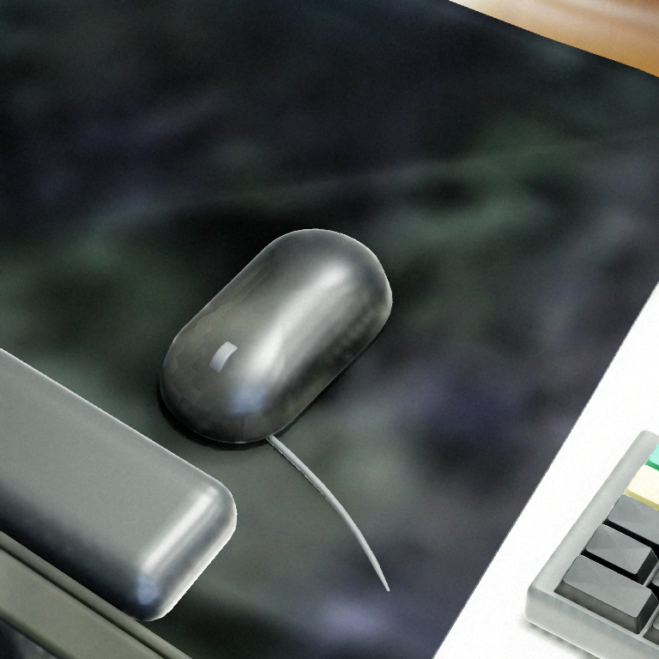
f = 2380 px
Query: When you look at this photo, can you tell me which of the two, the spot at x=11, y=522 or the dark grey mouse at x=238, y=359, is positioned farther away from the camera that took it?
Result: the dark grey mouse at x=238, y=359
Query: Between the spot at x=238, y=63 and the spot at x=488, y=627, what's closest to the camera?
Result: the spot at x=488, y=627
Query: Work out how far the spot at x=246, y=250 is from the camera's viewpoint.
Result: 104.3 cm
Query: What's the depth of the spot at x=598, y=284 in this frame?
Result: 103.2 cm
Query: How far away does the spot at x=364, y=99 sit from the point where this was shot?
Result: 110.3 cm
Query: Tell me the distance from the camera to the spot at x=75, y=126.
Result: 109.0 cm
